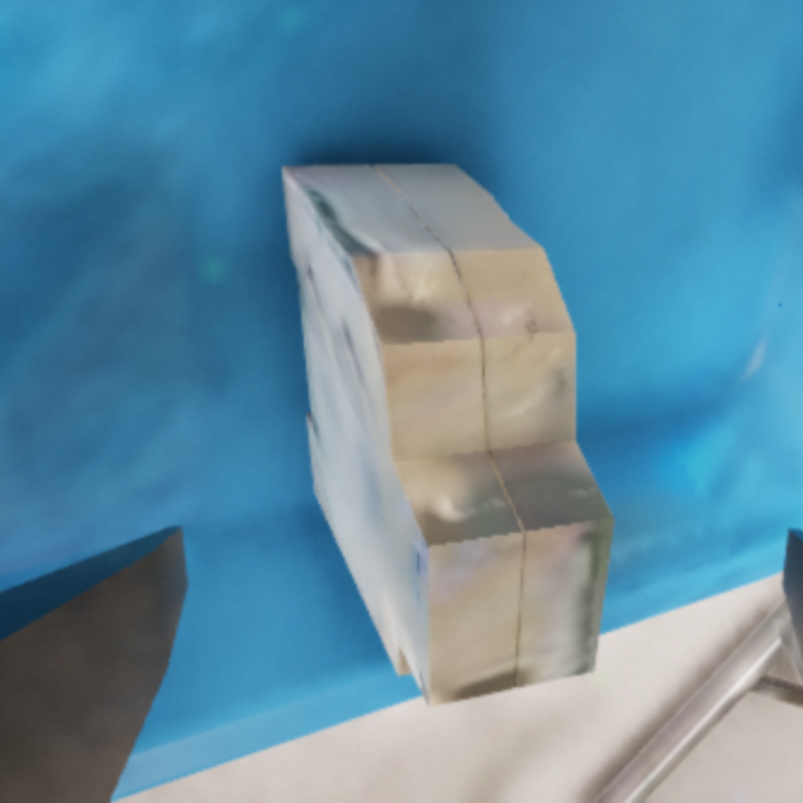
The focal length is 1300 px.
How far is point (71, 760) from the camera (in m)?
0.141
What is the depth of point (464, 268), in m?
0.170
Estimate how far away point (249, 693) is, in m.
0.218
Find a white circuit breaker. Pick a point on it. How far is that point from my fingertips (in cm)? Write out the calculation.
Where the fingertips would meet: pixel (485, 544), depth ≈ 17.9 cm
White circuit breaker: pixel (476, 507), depth ≈ 17.0 cm
Forward = object depth - fingertip depth = 17.0 - 17.9 = -0.9 cm
Right of the fingertips ≈ -0.1 cm
Down from the fingertips ≈ -0.6 cm
Straight-line distance = sqrt(forward^2 + right^2 + down^2) = sqrt((-0.9)^2 + (-0.1)^2 + (-0.6)^2) = 1.1 cm
